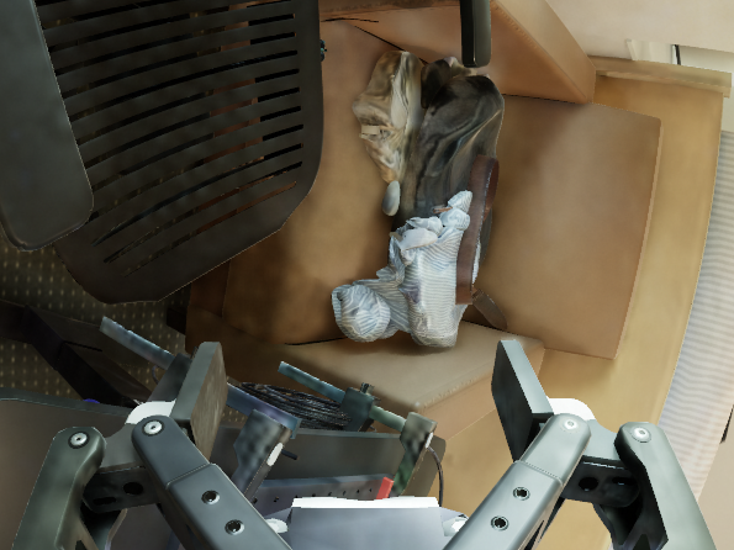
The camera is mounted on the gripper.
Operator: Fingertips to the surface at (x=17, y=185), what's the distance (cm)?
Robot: 17.1 centimeters
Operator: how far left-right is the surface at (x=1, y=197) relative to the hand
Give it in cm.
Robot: 16.1 centimeters left
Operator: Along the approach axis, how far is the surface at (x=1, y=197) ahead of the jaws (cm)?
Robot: 4.8 centimeters
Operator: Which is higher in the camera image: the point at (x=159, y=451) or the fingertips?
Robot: the fingertips
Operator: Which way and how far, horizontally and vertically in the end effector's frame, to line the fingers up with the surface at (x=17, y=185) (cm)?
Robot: 15.5 centimeters left, 4.5 centimeters up
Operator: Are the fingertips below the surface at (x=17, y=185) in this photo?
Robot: yes
